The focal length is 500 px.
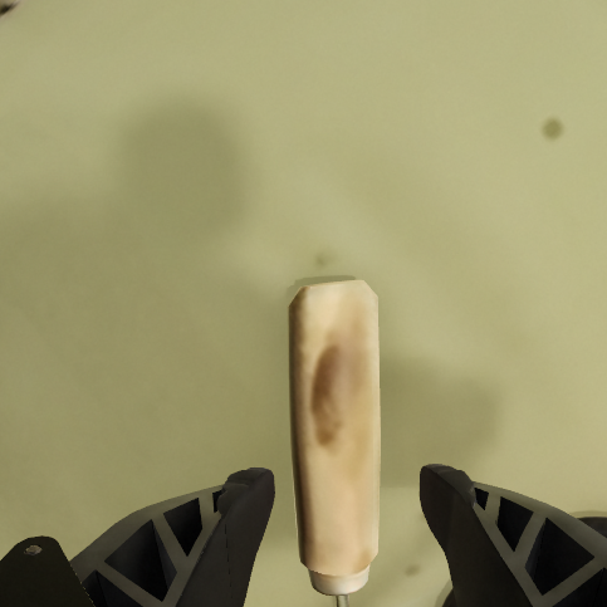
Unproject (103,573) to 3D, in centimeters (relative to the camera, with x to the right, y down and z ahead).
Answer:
(-3.0, 3.8, 6.1)

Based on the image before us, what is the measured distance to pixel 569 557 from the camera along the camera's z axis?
2.49 inches

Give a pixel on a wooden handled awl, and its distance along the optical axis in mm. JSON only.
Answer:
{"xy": [338, 352], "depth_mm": 116}

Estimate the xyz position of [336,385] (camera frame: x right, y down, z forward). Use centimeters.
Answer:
(0.8, 1.9, 11.6)

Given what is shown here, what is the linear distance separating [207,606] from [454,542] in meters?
0.050

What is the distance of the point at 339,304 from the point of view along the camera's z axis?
0.376 ft

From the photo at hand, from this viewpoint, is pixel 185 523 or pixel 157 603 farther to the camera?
pixel 185 523

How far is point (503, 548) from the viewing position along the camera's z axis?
0.208 ft

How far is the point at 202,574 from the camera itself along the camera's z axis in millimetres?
65

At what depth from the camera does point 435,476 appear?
10.2cm

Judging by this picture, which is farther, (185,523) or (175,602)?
(185,523)

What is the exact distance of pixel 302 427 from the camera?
0.121 meters

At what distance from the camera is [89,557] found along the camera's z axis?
6.5cm

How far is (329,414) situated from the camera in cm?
11.7

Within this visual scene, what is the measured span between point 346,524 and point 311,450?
0.90 inches

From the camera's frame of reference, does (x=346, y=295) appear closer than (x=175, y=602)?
No

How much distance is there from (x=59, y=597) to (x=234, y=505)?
4.4cm
